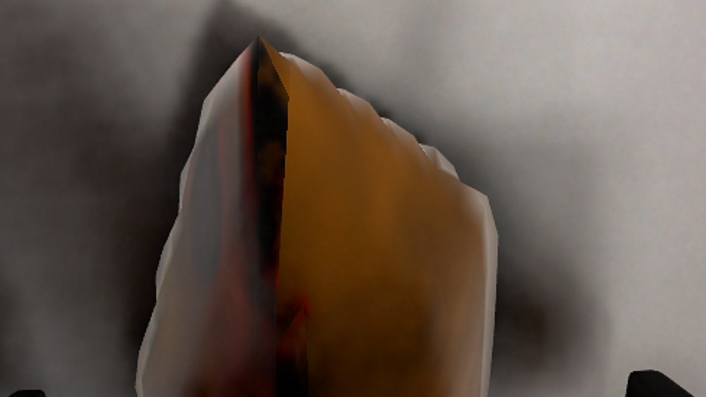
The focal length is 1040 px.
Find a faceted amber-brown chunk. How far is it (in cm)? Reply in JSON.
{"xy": [371, 364], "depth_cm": 8.3}
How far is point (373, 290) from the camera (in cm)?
8.3
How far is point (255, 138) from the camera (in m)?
0.081
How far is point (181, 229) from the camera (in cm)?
10.0
